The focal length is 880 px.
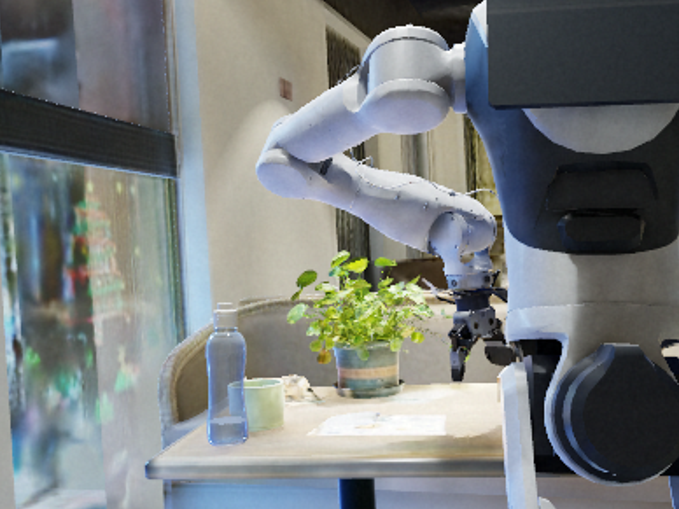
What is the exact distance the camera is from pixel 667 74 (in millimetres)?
994

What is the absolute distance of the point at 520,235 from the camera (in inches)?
44.76

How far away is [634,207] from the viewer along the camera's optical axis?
3.540 ft

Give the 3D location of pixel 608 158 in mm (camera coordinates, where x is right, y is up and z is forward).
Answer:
(322, 116, 1062)

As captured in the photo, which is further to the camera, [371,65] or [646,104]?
[371,65]

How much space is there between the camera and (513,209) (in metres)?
1.143

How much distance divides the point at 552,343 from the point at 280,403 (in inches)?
21.82

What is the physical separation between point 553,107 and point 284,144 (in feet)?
1.636

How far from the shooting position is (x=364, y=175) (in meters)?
1.445

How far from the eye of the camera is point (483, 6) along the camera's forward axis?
1.158 m

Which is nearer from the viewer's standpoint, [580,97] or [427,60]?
[580,97]

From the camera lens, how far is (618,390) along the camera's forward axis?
0.947 meters

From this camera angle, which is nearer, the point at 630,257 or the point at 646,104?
the point at 646,104

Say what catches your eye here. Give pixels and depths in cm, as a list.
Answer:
- white printed paper sheet [424,422]: 156.9 cm
- translucent water bottle [223,422]: 145.7 cm
- dark plant saucer [363,392]: 182.6 cm
- green potted plant [361,320]: 184.7 cm

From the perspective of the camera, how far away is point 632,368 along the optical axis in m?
0.950

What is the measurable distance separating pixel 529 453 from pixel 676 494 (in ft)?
0.710

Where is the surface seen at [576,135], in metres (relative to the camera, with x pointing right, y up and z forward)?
(0.284, 0.142, 1.058)

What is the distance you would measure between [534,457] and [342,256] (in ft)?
2.983
